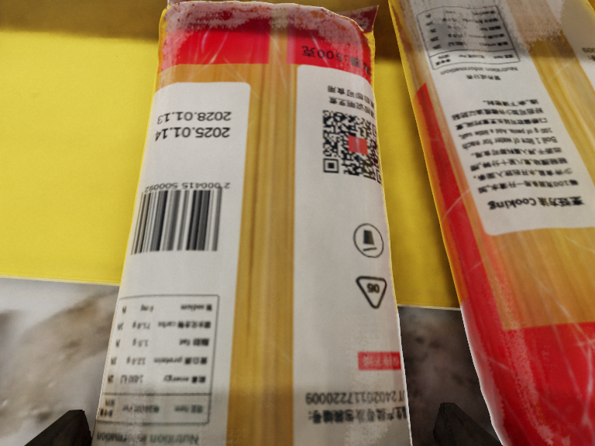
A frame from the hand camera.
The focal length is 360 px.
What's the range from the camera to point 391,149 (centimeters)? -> roughly 14.8 cm
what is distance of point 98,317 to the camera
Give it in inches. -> roughly 4.8 in
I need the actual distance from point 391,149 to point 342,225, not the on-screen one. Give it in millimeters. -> roughly 59 mm
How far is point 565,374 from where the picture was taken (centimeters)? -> roughly 8.6 cm
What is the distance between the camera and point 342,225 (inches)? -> roughly 4.1 in
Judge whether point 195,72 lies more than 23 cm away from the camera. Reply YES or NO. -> NO
